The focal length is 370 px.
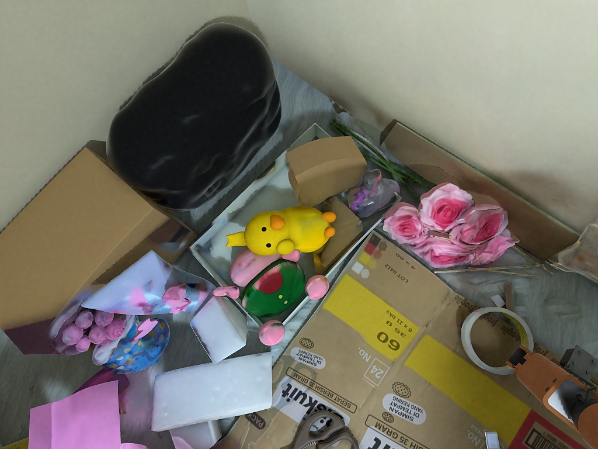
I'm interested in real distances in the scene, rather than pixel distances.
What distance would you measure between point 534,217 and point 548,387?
268mm

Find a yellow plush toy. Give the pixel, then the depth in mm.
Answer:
(288, 230), 567 mm

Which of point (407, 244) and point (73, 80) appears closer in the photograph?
point (73, 80)

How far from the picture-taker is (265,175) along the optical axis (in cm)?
65.2

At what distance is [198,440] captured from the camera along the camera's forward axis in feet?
1.806

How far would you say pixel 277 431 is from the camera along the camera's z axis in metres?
0.585

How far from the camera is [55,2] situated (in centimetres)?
41.6

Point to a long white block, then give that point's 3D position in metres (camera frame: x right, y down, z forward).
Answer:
(226, 383), at (-0.105, 0.232, 0.545)

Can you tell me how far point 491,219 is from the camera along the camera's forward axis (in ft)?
1.821

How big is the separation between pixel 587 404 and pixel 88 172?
643 mm

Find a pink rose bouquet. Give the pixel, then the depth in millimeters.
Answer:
[445,217], 562 millimeters

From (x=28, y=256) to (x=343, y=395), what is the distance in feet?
1.639

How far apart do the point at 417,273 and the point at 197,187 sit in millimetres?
379

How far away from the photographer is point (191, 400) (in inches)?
20.63

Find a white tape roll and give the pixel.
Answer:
[525,337]

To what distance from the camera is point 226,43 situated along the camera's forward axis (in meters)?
0.519

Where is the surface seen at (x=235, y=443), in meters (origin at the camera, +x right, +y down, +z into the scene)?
(-0.098, 0.340, 0.581)

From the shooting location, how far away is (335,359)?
0.602m

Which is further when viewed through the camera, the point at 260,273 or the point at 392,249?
the point at 392,249

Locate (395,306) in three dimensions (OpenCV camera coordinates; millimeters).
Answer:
(157, 133, 608)

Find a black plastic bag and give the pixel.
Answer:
(171, 156)

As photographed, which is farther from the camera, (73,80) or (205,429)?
(205,429)
